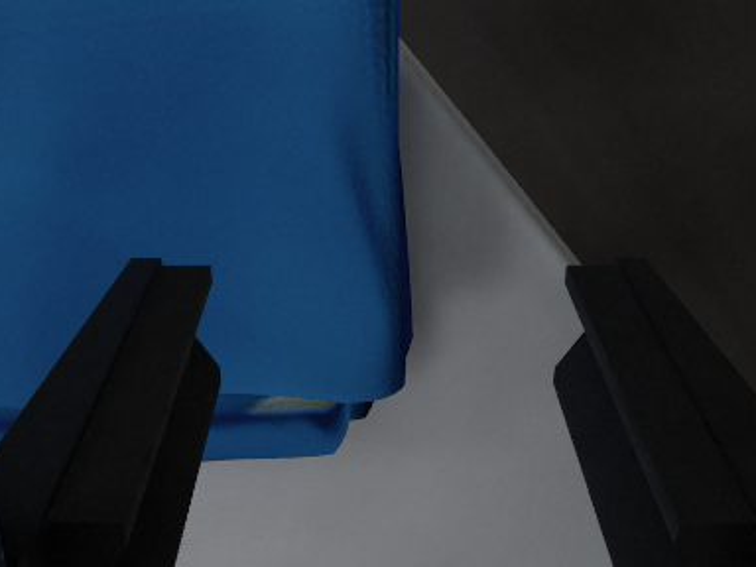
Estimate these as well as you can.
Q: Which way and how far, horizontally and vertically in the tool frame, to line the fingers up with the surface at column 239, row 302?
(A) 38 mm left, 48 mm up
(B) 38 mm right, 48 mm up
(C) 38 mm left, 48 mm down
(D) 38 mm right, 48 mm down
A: C
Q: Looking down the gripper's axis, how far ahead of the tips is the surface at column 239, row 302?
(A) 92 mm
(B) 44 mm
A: A
